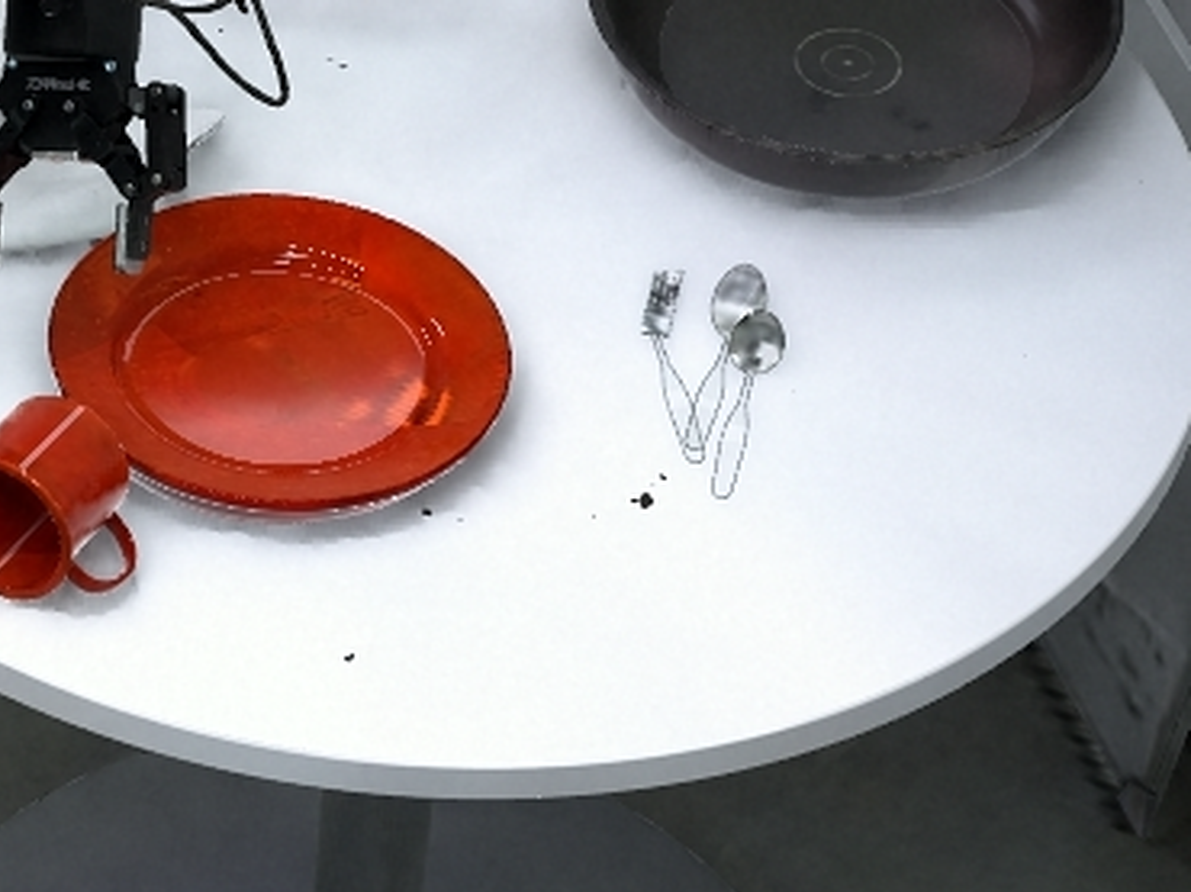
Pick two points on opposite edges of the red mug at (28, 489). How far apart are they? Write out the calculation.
True size ≈ 11.1 cm
Edge pixels: (24, 399), (35, 598)
Size in the image = √((35 − 24)² + (598 − 399)²) = 199 px
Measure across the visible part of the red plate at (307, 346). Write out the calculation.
True size ≈ 26.1 cm
Edge pixels: (49, 359), (511, 359)
Size in the image = 511 − 49 = 462 px
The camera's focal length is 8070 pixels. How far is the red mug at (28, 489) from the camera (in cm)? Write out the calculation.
Depth = focal length × true size ÷ size in the image = 8070 × 11.1 ÷ 199 = 450.1 cm
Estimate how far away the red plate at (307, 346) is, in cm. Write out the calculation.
Depth = focal length × true size ÷ size in the image = 8070 × 26.1 ÷ 462 = 455.9 cm
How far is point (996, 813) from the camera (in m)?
5.38
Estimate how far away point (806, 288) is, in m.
4.63
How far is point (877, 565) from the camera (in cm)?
446.8
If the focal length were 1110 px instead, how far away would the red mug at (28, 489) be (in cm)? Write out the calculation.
Depth = focal length × true size ÷ size in the image = 1110 × 11.1 ÷ 199 = 61.9 cm
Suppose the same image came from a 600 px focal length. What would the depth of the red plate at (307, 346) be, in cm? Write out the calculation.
Depth = focal length × true size ÷ size in the image = 600 × 26.1 ÷ 462 = 33.9 cm
